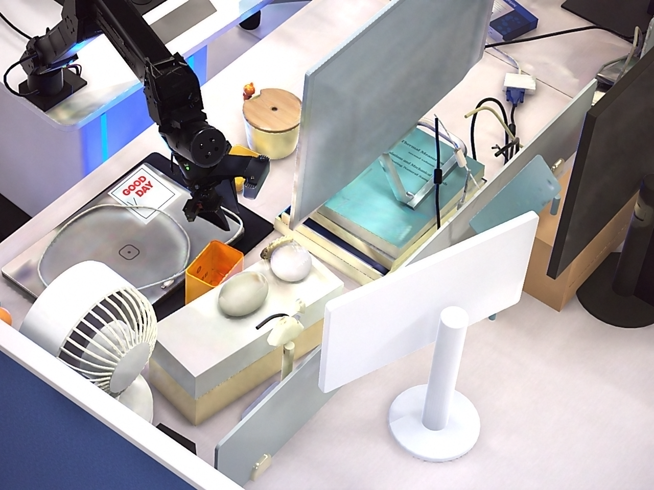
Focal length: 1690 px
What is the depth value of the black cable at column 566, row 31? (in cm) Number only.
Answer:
307
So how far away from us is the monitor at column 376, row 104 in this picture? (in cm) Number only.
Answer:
251
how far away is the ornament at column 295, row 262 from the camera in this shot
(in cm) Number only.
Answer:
254
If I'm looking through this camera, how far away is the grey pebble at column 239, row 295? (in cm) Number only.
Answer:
249
